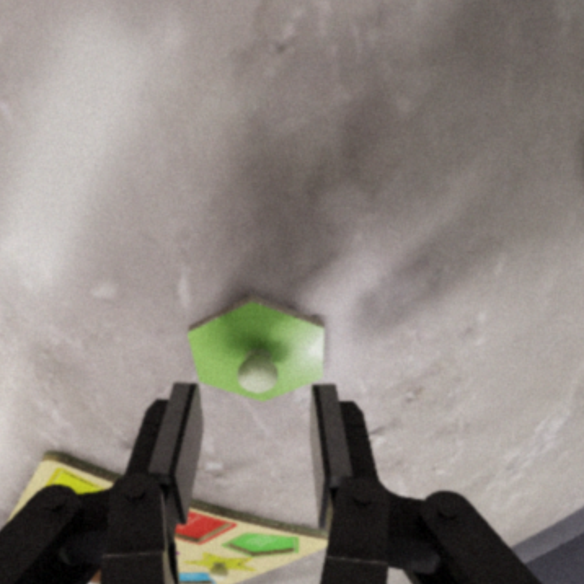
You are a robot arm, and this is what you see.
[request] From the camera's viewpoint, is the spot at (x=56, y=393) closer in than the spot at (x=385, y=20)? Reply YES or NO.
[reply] NO
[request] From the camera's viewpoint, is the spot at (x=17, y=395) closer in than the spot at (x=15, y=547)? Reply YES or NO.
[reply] NO
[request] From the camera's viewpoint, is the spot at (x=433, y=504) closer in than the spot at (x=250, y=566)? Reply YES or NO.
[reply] YES
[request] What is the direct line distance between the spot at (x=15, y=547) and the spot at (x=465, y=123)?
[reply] 5.7 inches
